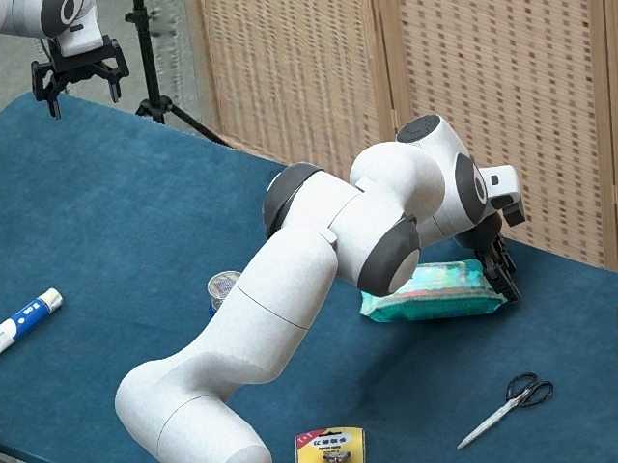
Q1. Determine whether the black tripod @ (154, 99) is positioned farther from the camera than the black handled scissors @ (484, 426). Yes or no?
A1. yes

Q2. Find out if point (155, 217) is farther than 290 centimetres from the camera
Yes or no?
A2. yes

Q3. the depth at point (551, 285)? A rough figure will do. Say it as you would aloud.
A3. four hundred fifty centimetres

Q4. I want to know how far the black tripod @ (154, 99) is from the black handled scissors @ (484, 426). A rough figure will do. Say it as you would aloud.
A4. one hundred forty-four centimetres

Q5. Camera distance of point (75, 214)? A rough figure will do. Say it as you would aloud.
A5. four hundred seventy-four centimetres

Q6. Along the viewing direction, how far away is point (246, 149)? A rough figure will do. Say it as you would aloud.
A6. five hundred ninety centimetres

Q7. What's the 3D distance point (155, 217) to point (75, 214)? A rough figure will do. Say it as you would aloud.
A7. thirteen centimetres

Q8. Say the depth of point (220, 290). A rough figure will do. Say it as you would aloud.
A8. four hundred thirty-four centimetres

